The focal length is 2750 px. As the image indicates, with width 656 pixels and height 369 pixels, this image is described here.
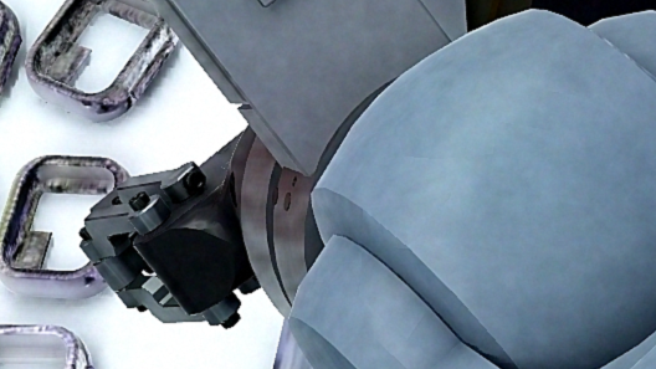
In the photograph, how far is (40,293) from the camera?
906 millimetres

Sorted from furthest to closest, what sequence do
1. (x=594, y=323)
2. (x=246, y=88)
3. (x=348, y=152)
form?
(x=246, y=88) → (x=348, y=152) → (x=594, y=323)

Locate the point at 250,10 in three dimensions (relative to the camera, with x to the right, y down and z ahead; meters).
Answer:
(-0.016, -0.036, 0.567)

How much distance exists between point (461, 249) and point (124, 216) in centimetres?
23.4

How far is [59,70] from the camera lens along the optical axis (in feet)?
3.137

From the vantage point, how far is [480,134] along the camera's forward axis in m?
0.495

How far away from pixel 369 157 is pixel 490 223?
0.104 feet

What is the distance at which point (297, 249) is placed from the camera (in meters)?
0.576

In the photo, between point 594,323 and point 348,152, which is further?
point 348,152

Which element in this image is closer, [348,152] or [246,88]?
[348,152]

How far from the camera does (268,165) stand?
1.972ft

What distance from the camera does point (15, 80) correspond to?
96.3 cm

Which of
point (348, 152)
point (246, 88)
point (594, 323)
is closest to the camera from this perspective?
point (594, 323)

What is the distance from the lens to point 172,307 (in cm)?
72.9

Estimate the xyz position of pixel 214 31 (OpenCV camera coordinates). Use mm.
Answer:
(-23, -31, 566)

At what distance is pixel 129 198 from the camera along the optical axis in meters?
0.737

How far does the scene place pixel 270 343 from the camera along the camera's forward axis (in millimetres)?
876

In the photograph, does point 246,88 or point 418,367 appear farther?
point 246,88

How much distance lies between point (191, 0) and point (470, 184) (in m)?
0.098

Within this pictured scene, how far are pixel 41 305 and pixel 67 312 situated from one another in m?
0.010

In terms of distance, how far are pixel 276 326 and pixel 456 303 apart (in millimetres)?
393

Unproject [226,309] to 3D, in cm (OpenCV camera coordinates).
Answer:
(-2.6, 3.2, 70.7)

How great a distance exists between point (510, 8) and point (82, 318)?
19.7 centimetres
